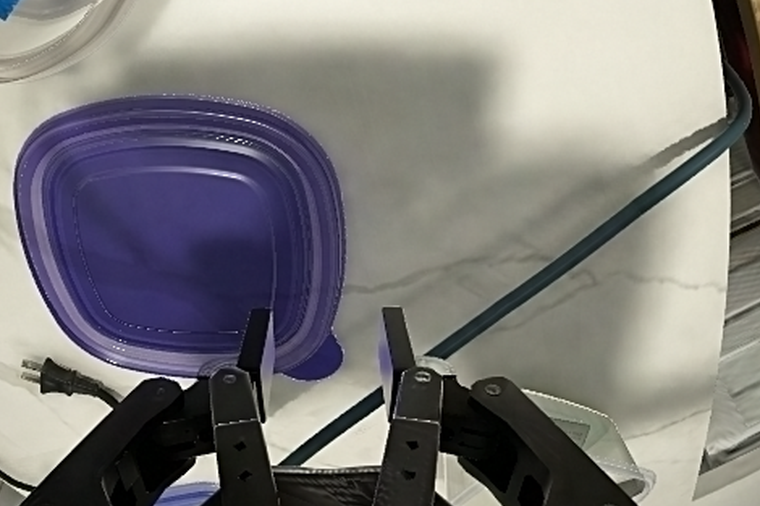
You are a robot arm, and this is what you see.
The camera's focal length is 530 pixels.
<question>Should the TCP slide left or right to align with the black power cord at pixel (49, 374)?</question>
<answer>That's left.</answer>
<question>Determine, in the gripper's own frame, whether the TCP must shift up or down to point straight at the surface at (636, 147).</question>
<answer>Move the gripper up.</answer>
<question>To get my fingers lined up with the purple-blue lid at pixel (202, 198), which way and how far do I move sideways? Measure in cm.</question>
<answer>Maybe 5.7 cm to the left.</answer>
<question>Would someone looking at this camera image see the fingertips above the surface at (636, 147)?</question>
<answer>No.</answer>
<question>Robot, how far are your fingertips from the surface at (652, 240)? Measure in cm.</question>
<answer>Estimated at 19.8 cm.</answer>
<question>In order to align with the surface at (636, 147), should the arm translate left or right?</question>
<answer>Right for the surface at (636, 147).</answer>
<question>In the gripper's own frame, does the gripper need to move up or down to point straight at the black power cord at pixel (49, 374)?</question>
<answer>You'd move down.</answer>
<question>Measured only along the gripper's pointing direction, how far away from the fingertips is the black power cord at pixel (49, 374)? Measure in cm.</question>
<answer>8.6 cm along the approach axis.</answer>
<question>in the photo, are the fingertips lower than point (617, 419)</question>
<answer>No.</answer>
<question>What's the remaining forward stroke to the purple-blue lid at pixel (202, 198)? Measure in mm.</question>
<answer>Estimated 73 mm.</answer>
